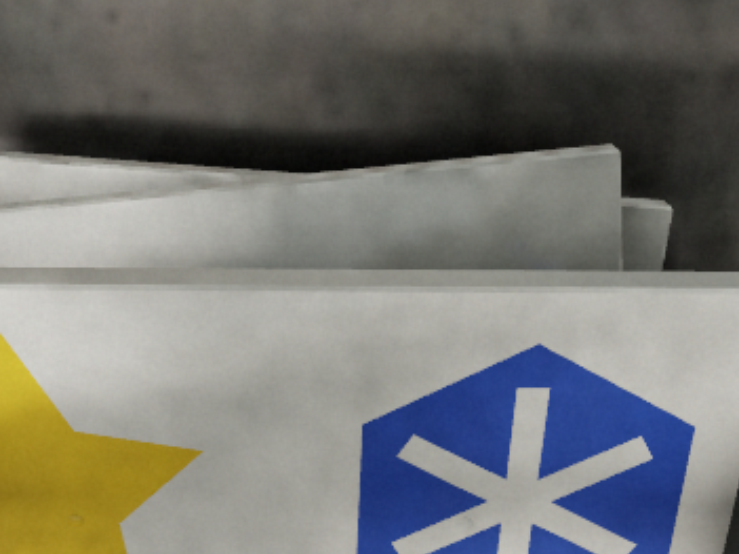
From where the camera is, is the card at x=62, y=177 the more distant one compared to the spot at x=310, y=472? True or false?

True.

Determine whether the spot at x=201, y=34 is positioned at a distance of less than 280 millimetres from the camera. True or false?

True.

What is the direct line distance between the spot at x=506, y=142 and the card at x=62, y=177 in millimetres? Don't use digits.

Forty-five millimetres.

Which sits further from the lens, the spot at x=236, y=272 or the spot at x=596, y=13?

The spot at x=596, y=13.

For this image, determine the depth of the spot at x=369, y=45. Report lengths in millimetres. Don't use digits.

One hundred thirty-three millimetres.

